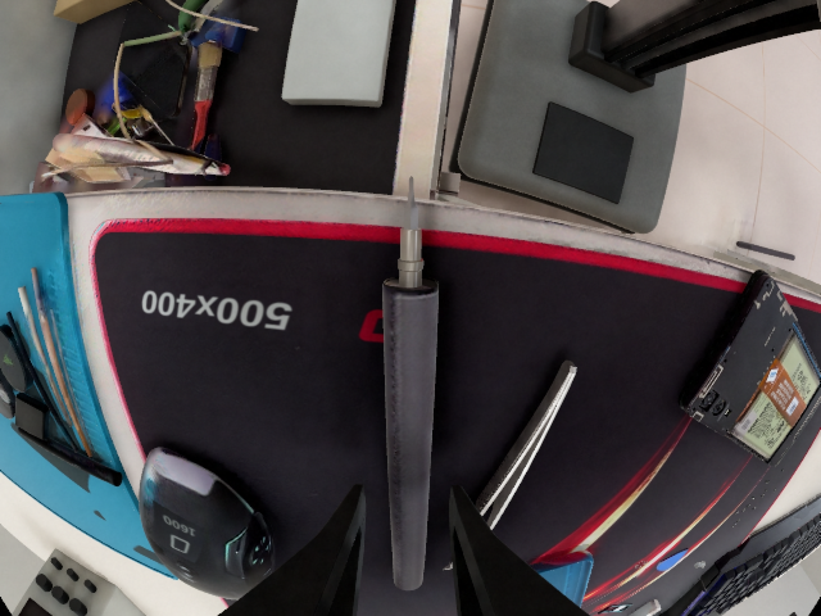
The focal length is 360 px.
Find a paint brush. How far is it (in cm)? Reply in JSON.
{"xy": [213, 48], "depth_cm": 19.1}
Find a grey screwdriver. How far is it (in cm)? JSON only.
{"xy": [414, 361], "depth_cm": 10.1}
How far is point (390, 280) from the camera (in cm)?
10.6
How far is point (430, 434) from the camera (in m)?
0.12
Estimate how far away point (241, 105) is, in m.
0.23
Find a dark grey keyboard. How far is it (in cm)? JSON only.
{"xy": [716, 573], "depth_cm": 19.4}
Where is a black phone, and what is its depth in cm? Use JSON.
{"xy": [758, 416], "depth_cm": 12.4}
